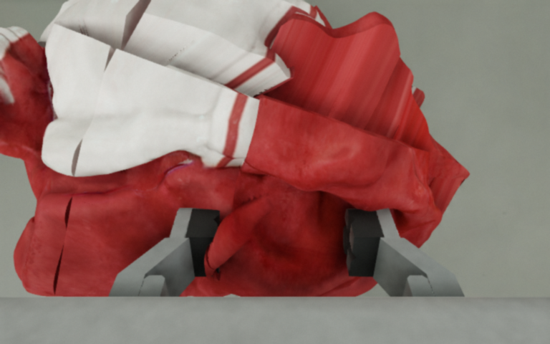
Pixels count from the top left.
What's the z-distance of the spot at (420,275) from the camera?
120 mm

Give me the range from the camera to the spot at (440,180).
180 mm

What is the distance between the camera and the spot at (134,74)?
143 mm

